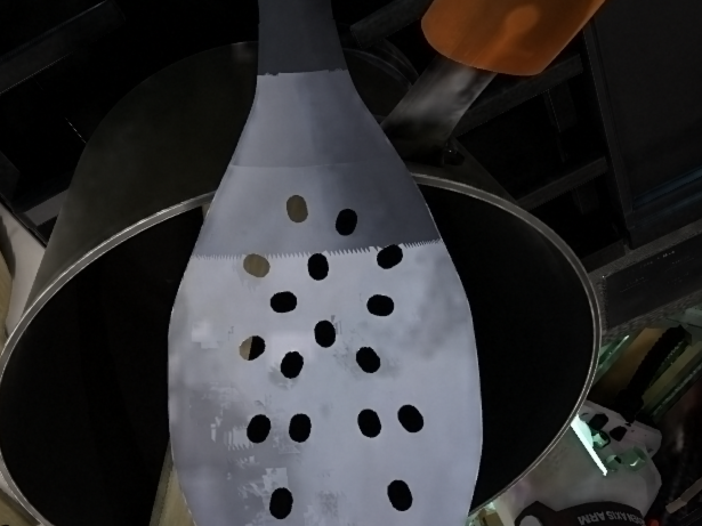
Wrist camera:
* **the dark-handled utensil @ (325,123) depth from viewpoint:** 16.1cm
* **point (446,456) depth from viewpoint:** 15.2cm
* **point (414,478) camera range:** 15.2cm
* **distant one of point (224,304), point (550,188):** Point (550,188)
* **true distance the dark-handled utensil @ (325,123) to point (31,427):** 14.7cm
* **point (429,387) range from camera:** 15.7cm
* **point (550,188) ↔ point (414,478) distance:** 23.5cm
